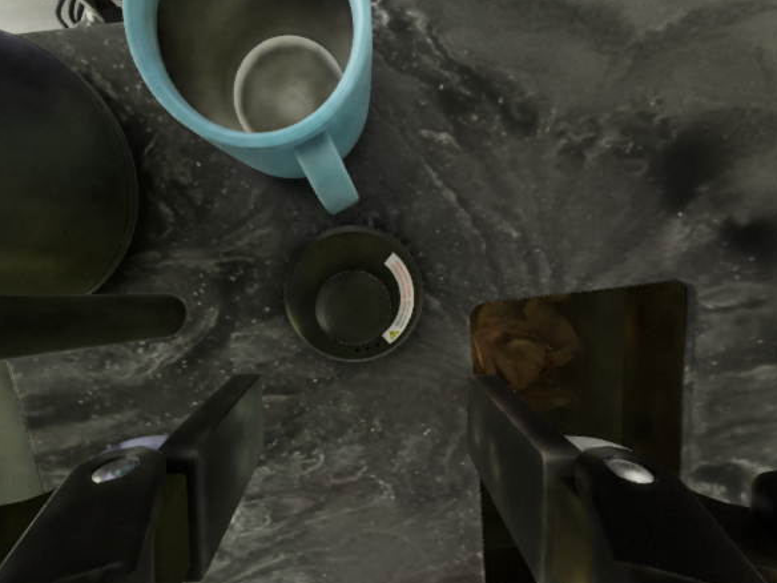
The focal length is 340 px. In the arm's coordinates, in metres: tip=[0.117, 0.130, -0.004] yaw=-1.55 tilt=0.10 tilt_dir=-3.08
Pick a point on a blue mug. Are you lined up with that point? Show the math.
Blue mug: at (293, 77)
Where the gripper would land: (360, 321)
Gap right in the image ≈ -0.037 m
Gap up in the image ≈ 0.127 m
Image right, in the arm's axes = (cos(yaw), sin(yaw)) = (cos(-1.55), sin(-1.55)) = (0.021, -1.000)
Image up, in the arm's axes = (-sin(yaw), cos(yaw)) = (1.000, 0.021)
Move = gap right × image right + gap up × image up = -0.037 × (0.021, -1.000) + 0.127 × (1.000, 0.021) = (0.126, 0.040) m
Target = tip + move = (0.117, 0.130) + (0.126, 0.040) = (0.243, 0.170) m
Distance to move = √(0.126² + 0.040²) = 0.132 m
Lined up (within 0.02 m)? 0.132 ≥ 0.02, so no
